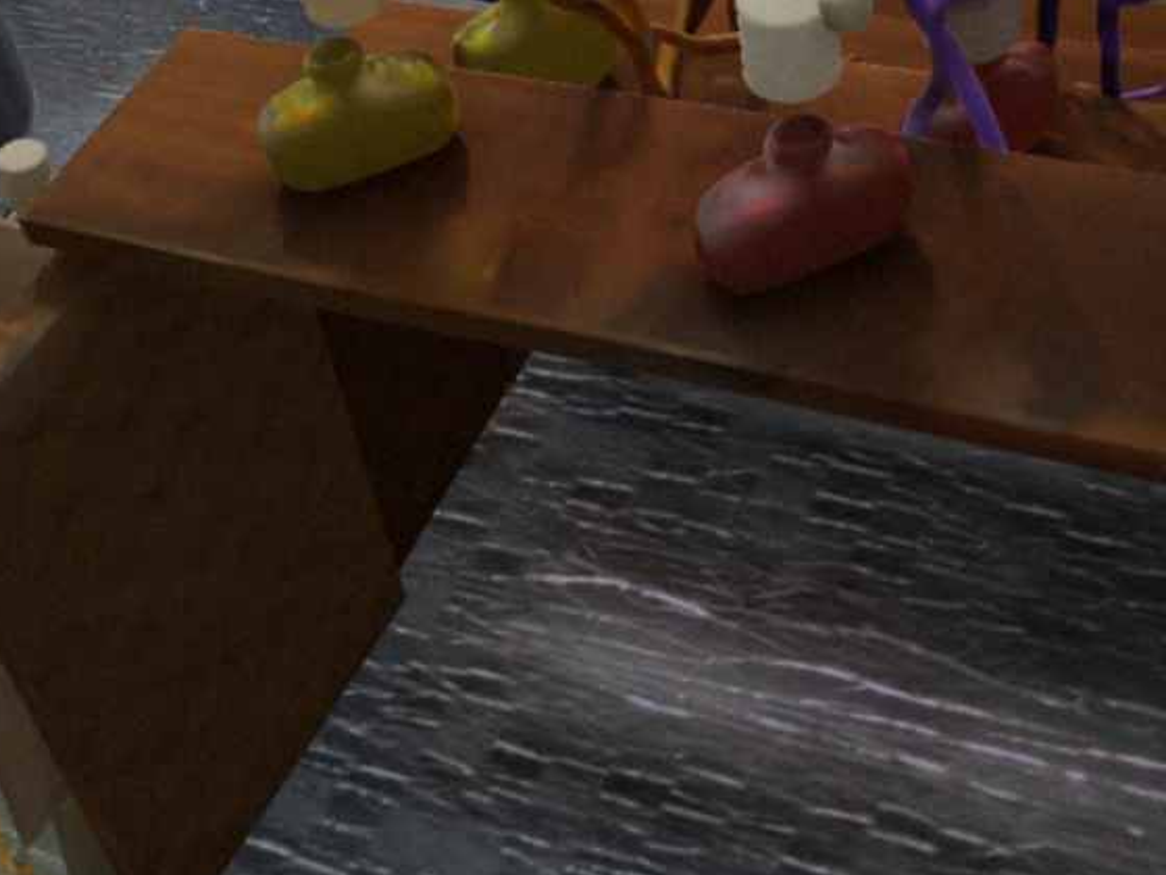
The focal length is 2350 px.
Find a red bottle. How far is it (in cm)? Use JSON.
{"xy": [842, 203], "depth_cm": 44.0}
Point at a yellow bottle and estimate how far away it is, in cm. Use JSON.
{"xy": [332, 142], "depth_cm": 49.1}
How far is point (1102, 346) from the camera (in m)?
0.428
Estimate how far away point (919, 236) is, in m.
0.458
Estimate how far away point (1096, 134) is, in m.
0.542
